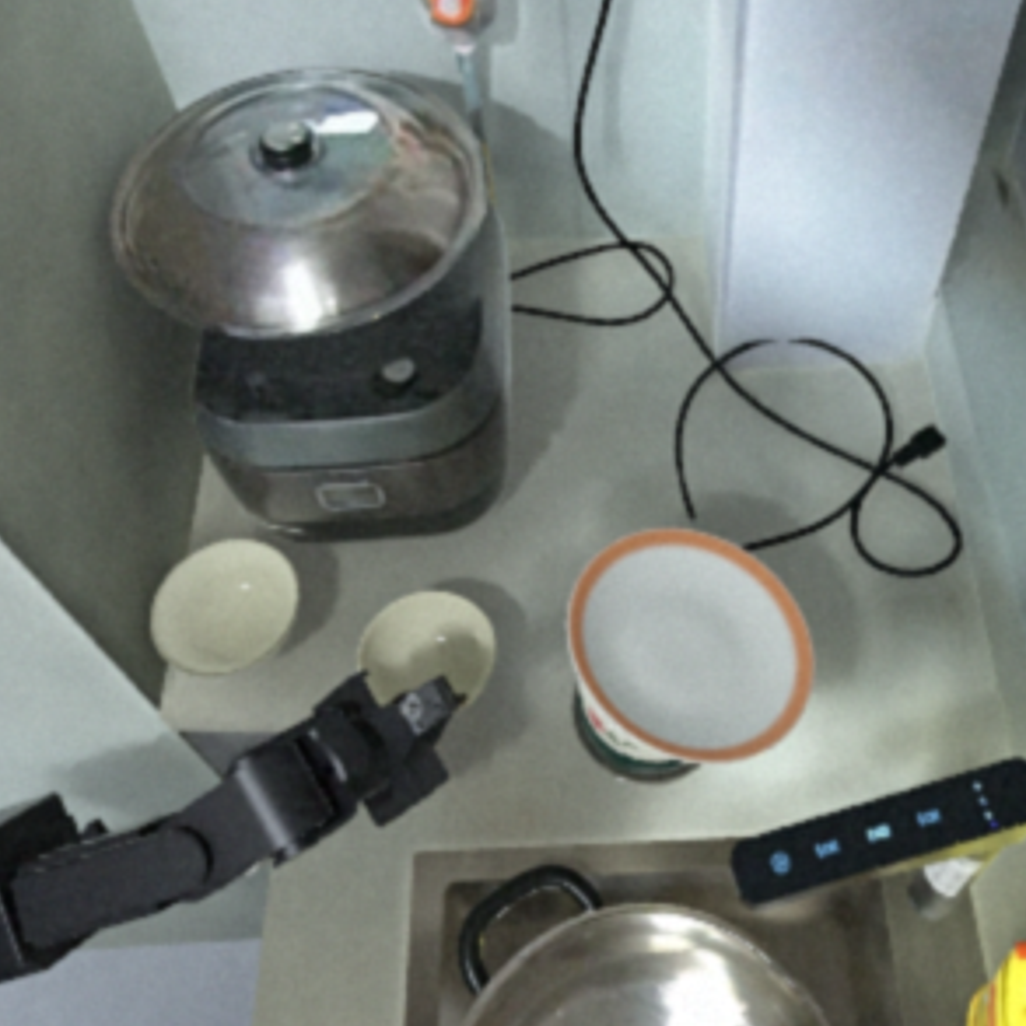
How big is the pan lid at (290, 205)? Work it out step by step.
Real size ≈ 30.1 cm
Opposite edges: (119, 263), (479, 143)
Size in pixels = √((479 − 119)² + (263 − 143)²) = 379 px
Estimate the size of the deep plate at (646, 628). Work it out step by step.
Real size ≈ 19.6 cm
Opposite edges: (598, 553), (783, 738)
Size in pixels = √((783 − 598)² + (738 − 553)²) = 262 px
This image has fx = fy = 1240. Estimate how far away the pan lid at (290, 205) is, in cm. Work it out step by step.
Distance = focal length × real size ÷ size in pixels = 1240 × 30.1 ÷ 379 = 98.5 cm
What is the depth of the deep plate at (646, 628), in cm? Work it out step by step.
Distance = focal length × real size ÷ size in pixels = 1240 × 19.6 ÷ 262 = 92.8 cm
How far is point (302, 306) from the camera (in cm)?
92.5
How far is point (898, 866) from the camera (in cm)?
74.0
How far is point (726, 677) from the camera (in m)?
0.95
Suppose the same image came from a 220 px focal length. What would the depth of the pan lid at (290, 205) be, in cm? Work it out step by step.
Distance = focal length × real size ÷ size in pixels = 220 × 30.1 ÷ 379 = 17.5 cm
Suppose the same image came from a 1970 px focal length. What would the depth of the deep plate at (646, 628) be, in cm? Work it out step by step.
Distance = focal length × real size ÷ size in pixels = 1970 × 19.6 ÷ 262 = 147.4 cm
